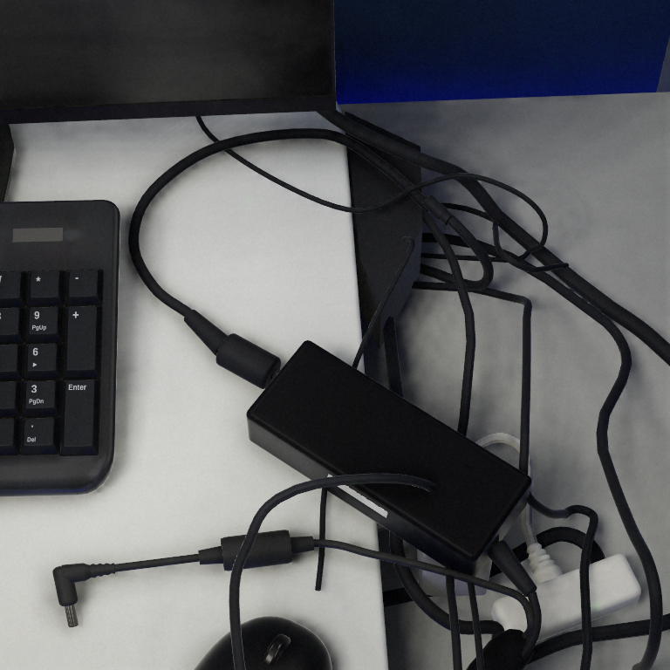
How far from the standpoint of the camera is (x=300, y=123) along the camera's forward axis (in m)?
0.967

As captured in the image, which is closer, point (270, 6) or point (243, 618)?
point (270, 6)

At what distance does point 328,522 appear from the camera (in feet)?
2.794

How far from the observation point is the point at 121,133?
96.5 centimetres

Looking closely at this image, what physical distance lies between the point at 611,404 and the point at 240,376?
18.8 centimetres

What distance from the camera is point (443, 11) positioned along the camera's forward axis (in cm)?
97.9

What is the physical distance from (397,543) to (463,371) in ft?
0.349

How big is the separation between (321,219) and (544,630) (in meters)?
0.243

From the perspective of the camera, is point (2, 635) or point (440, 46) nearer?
point (2, 635)

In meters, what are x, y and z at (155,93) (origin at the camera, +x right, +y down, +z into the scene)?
(-0.079, -0.107, 0.788)

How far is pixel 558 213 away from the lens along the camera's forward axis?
3.292ft

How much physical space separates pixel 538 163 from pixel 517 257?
7.0 cm

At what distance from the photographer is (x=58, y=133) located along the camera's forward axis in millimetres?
965

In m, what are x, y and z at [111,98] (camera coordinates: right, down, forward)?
(-0.099, -0.105, 0.790)

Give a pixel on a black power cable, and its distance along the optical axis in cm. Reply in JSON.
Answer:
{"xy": [263, 556], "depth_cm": 82.7}

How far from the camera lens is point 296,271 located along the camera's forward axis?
3.020ft

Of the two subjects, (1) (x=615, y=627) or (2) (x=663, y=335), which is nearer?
(1) (x=615, y=627)

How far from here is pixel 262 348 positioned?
0.888 metres
